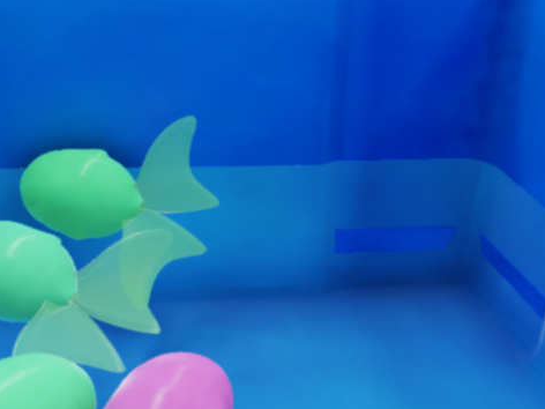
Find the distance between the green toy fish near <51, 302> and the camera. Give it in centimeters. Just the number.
15.1
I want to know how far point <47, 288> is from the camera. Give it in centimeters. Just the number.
15.1
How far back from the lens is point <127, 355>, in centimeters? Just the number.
18.6
